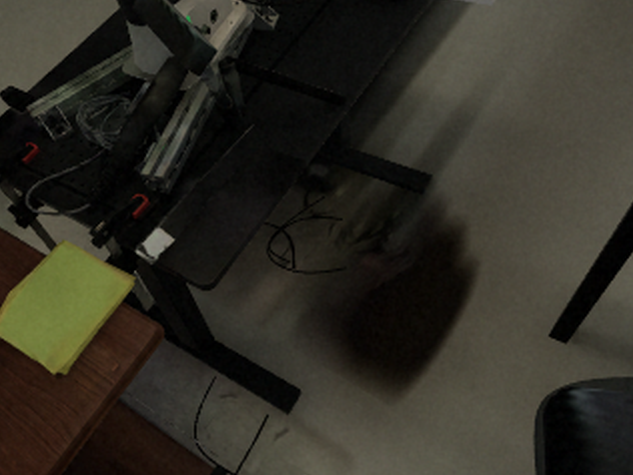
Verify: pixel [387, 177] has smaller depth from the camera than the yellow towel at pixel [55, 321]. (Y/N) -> N
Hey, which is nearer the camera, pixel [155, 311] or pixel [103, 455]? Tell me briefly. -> Of pixel [103, 455] and pixel [155, 311], the one nearer the lens is pixel [103, 455].
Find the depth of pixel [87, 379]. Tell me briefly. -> The estimated depth of pixel [87, 379] from the camera is 643 mm.
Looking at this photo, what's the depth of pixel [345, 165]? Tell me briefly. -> The camera is separated from pixel [345, 165] by 1811 mm.
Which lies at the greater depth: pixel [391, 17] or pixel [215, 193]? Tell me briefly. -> In this photo, of pixel [391, 17] and pixel [215, 193], the more distant one is pixel [391, 17].
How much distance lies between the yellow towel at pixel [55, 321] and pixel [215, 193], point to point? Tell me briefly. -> The distance from the yellow towel at pixel [55, 321] to pixel [215, 193] is 303 mm.
